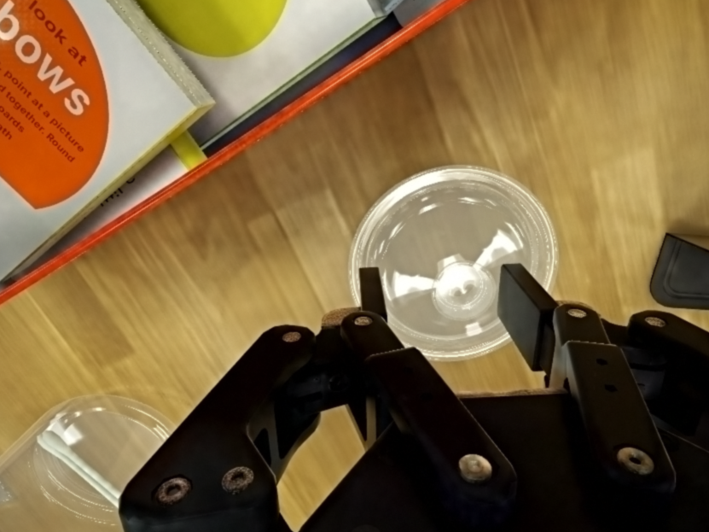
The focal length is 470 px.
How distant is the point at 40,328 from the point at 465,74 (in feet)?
0.741

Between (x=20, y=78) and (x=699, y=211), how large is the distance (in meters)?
0.261

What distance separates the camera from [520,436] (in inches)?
3.39

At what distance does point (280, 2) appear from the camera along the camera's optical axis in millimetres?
141

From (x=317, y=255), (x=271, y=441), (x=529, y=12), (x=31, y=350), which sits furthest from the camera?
(x=31, y=350)

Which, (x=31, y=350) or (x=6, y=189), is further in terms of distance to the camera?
(x=31, y=350)

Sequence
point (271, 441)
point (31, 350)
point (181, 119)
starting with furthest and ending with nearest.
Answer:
point (31, 350), point (181, 119), point (271, 441)

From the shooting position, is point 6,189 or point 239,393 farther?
point 6,189

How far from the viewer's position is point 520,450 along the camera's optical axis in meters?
0.083

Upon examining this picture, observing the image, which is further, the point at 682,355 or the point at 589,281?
the point at 589,281

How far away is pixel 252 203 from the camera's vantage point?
8.14 inches

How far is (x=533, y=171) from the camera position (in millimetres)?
199

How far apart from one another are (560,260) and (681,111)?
7.9 centimetres

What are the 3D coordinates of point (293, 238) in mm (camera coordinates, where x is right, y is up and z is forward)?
(-27, 12, 213)

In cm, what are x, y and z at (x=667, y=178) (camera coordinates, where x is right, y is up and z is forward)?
(13.9, 3.9, 19.9)

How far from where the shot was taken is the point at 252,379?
0.333 feet

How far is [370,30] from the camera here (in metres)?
0.177

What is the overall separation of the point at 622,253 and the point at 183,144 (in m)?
0.193

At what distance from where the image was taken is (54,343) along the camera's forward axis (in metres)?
0.235

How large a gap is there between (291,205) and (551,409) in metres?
0.144

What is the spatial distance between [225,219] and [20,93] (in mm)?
87

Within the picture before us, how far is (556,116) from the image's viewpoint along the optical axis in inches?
7.50

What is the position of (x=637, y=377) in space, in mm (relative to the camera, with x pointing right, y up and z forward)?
(76, -30, 121)
